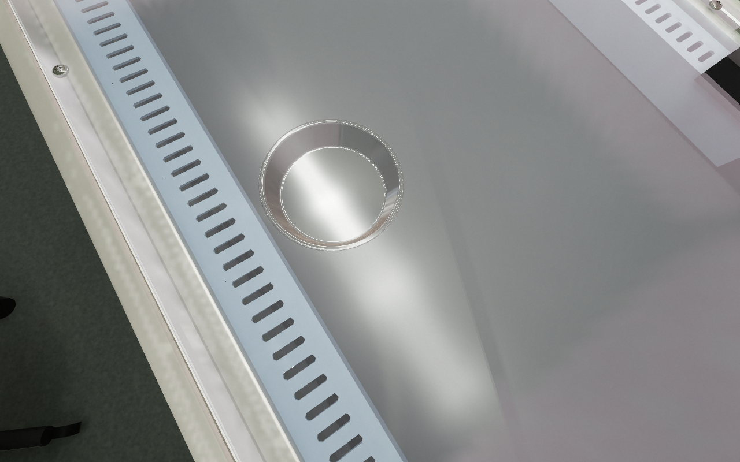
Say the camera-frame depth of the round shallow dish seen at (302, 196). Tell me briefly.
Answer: 18.1 centimetres from the camera.
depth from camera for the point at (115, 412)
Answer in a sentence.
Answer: I'd say 79.9 centimetres.
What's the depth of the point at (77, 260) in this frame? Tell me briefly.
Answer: Maybe 89.7 centimetres.
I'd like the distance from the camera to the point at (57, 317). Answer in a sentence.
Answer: The point at (57, 317) sits about 85.2 centimetres away.
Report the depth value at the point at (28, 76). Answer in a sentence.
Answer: It's 19.5 centimetres away.
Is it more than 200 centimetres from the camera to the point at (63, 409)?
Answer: No
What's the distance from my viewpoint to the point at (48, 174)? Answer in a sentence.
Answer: I'd say 96.2 centimetres.
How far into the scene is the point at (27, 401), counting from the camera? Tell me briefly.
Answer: About 79.3 centimetres from the camera.
